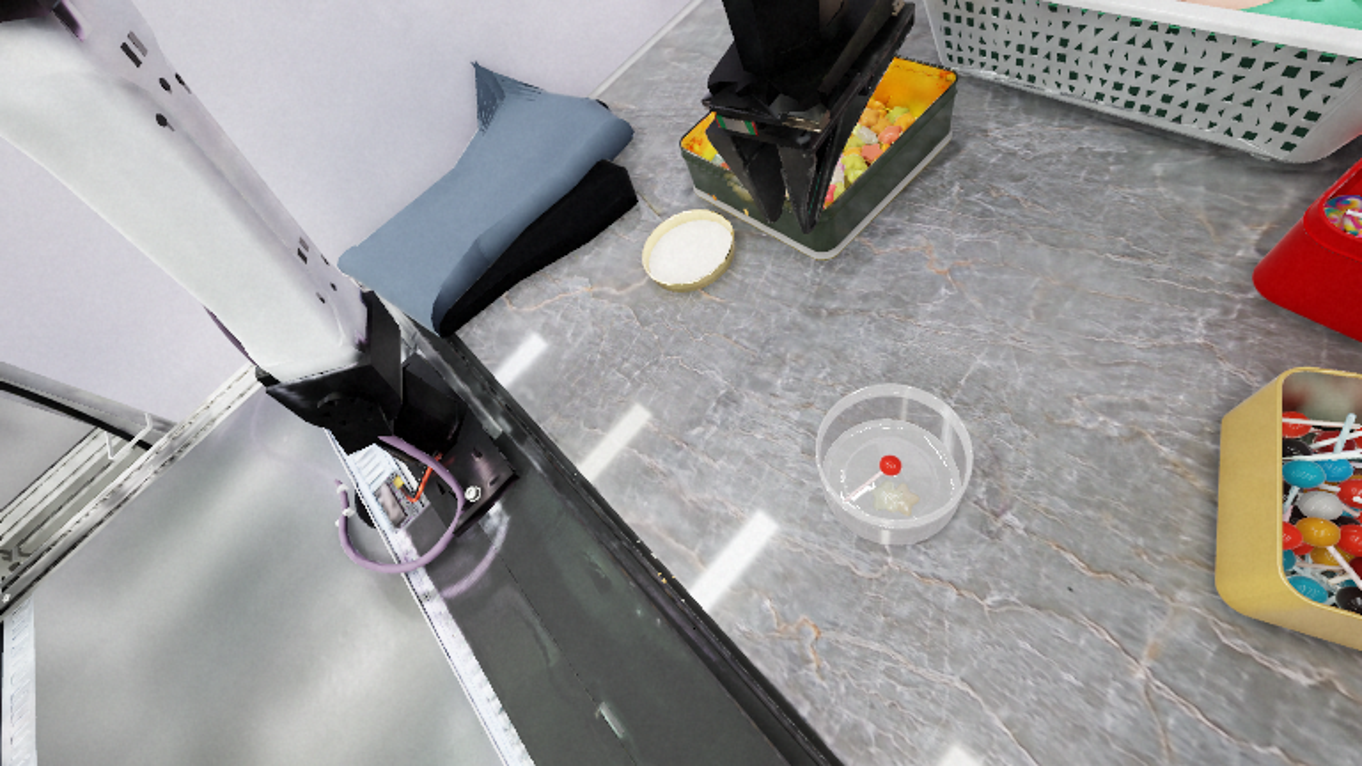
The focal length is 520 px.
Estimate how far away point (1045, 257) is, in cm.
37.5
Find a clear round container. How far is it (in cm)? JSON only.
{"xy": [839, 456], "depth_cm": 35.4}
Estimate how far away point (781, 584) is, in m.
0.330
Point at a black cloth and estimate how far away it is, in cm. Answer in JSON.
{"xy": [587, 208], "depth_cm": 53.1}
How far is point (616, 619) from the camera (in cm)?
35.1
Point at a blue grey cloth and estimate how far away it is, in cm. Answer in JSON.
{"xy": [536, 153], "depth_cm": 57.1}
